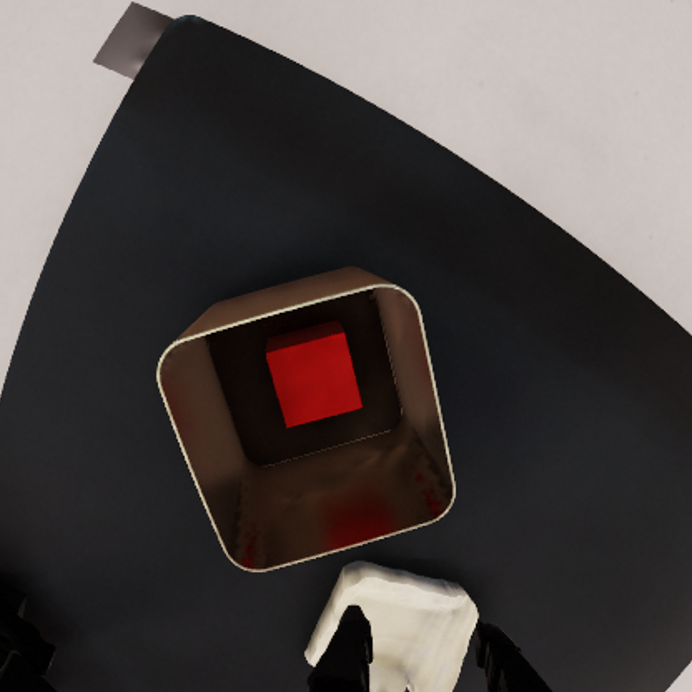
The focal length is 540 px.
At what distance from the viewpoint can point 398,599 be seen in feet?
0.808

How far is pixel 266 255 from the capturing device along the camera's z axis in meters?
0.216

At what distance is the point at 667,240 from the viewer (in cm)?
23.3

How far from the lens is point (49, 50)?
7.45 inches

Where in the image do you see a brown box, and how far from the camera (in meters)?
(398, 483), 0.188 meters

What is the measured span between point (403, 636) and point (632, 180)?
0.866 ft

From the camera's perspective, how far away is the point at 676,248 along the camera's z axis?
0.770 feet

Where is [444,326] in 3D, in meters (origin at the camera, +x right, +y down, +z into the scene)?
(0.042, -0.009, 0.230)

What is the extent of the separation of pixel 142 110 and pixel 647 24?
23.9 cm

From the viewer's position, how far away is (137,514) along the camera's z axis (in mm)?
232

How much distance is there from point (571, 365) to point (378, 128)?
0.455 feet

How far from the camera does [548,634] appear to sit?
274 millimetres

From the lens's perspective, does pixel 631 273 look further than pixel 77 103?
Yes

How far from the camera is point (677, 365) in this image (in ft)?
0.806

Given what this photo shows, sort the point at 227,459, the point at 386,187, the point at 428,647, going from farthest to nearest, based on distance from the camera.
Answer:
the point at 428,647
the point at 386,187
the point at 227,459

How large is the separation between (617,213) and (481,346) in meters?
0.094

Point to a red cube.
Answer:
(315, 395)

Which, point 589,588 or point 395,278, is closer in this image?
point 395,278

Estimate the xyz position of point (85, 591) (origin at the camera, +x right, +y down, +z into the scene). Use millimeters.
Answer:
(-139, 121, 237)
